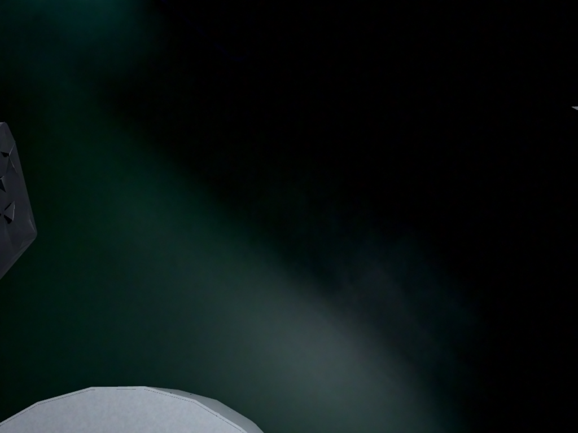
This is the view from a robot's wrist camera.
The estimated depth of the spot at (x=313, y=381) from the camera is 90 cm.
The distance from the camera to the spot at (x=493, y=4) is 118 cm.
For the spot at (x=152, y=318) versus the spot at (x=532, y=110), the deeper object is the spot at (x=532, y=110).
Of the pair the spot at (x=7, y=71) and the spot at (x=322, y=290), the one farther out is the spot at (x=7, y=71).
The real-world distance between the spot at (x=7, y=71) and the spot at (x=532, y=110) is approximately 112 cm.
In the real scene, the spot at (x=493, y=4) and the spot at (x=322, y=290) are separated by 77 cm, point to point.
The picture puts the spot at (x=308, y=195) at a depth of 101 cm.
